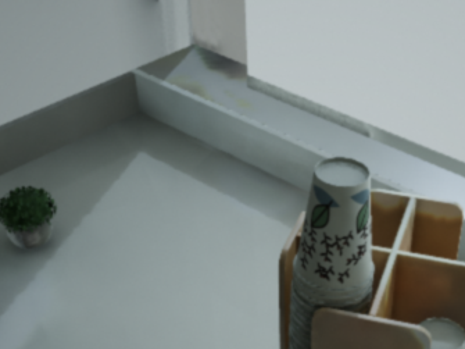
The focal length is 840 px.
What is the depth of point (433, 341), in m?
0.887
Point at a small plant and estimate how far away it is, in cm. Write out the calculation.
Position in the image: (28, 214)
Edge pixels: (11, 189), (47, 240)
Apparent size = √((47 - 11)² + (240 - 189)²) = 62 px
Real size ≈ 12.1 cm
Depth = focal length × real size / apparent size = 840 × 12.1 / 62 = 163.9 cm
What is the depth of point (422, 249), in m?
1.051
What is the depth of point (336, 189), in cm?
78.8
